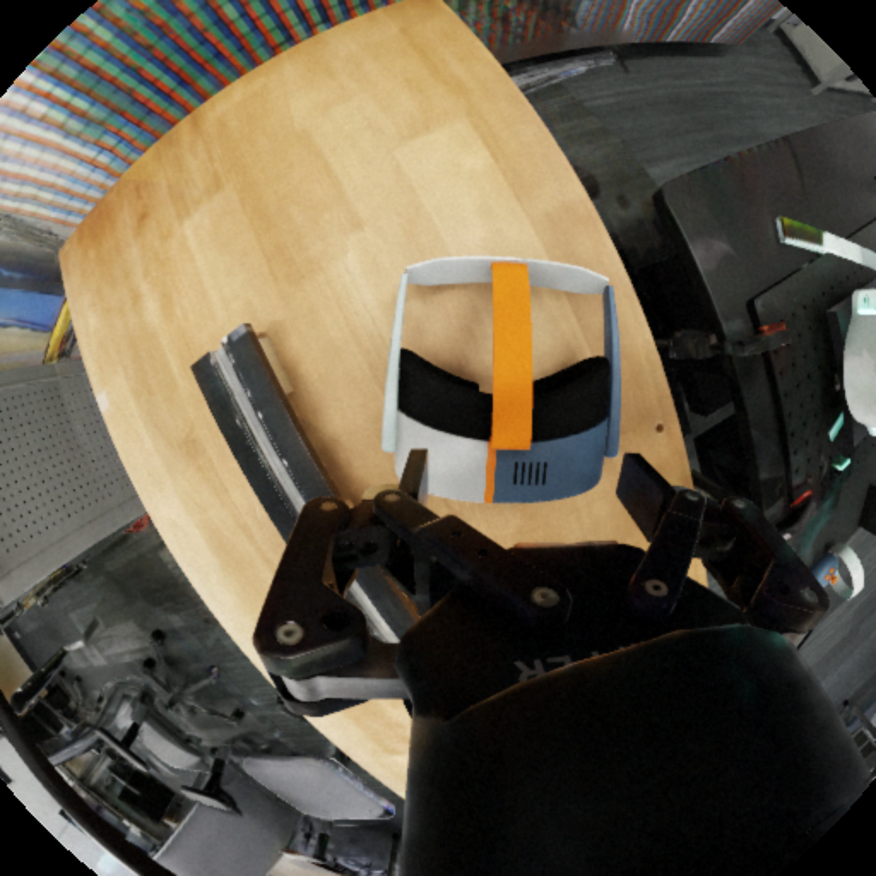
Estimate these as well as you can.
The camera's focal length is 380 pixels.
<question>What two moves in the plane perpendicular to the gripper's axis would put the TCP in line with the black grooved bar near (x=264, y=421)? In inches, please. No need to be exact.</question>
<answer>Go 7 inches left and 1 inch down.</answer>
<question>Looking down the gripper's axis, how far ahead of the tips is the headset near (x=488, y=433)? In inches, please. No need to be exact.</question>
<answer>About 3 inches, forward only.</answer>
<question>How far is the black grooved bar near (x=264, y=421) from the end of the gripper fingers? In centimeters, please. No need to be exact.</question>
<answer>Distance is 21 centimeters.</answer>
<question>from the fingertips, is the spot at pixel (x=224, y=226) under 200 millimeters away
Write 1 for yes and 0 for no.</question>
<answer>0</answer>
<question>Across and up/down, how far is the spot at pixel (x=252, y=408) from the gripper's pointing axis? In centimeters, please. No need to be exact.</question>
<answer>It's 19 centimeters left and 1 centimeter down in the gripper's frame.</answer>
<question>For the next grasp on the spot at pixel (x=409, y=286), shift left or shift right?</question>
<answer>The spot at pixel (x=409, y=286)? left.</answer>
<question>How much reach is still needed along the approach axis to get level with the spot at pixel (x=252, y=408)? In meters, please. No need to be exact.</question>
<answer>Looks like 0.11 meters.</answer>
